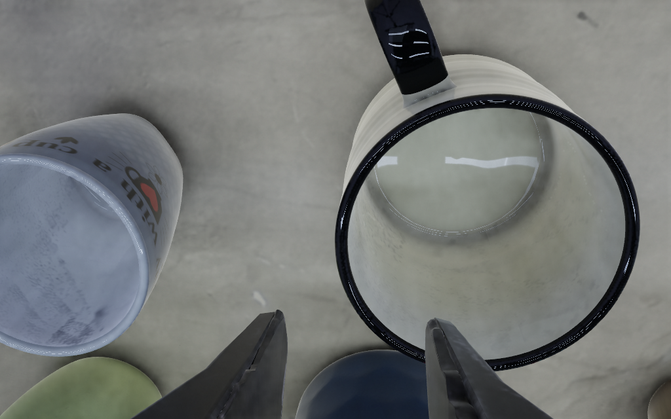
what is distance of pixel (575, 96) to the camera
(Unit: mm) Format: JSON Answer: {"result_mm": 278}
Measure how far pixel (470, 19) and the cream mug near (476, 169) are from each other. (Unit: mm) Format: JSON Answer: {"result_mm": 59}
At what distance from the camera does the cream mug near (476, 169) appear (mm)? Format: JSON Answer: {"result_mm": 285}
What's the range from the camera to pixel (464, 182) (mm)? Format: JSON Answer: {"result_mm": 287}
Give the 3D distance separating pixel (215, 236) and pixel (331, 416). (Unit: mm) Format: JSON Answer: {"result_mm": 92}
